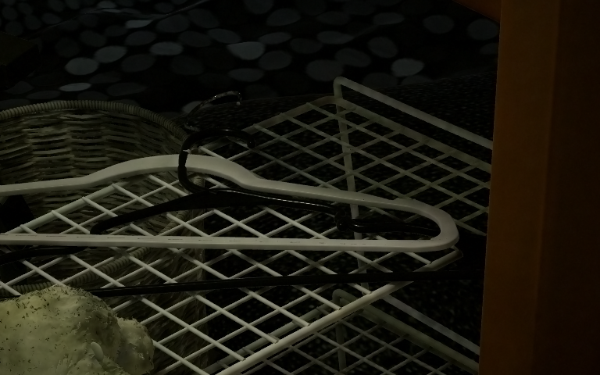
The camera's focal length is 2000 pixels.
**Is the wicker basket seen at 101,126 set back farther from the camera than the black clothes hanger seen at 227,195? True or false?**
true

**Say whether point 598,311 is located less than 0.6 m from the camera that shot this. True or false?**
false

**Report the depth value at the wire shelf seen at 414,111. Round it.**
1.5 m

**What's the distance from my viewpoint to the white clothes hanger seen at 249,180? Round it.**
1.4 m

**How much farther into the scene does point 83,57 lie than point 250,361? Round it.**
1.1 m

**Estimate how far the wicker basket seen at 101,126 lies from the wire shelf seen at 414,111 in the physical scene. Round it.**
0.3 m

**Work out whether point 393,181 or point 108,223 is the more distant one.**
point 393,181

